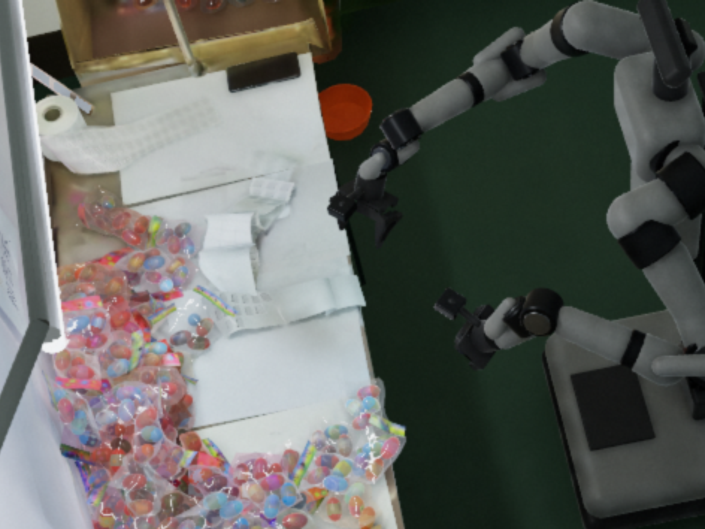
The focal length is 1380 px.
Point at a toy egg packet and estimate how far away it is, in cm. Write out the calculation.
Location: (153, 487)
Edges: (115, 472), (161, 500)
Size in the image = √((161 − 115)² + (500 − 472)²) = 54 px
Physical size ≈ 9.5 cm
Depth = focal length × physical size ÷ size in the image = 1380 × 9.5 ÷ 54 = 242.8 cm
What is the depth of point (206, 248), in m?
2.828
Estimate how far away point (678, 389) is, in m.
3.154
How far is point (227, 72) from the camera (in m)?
3.125
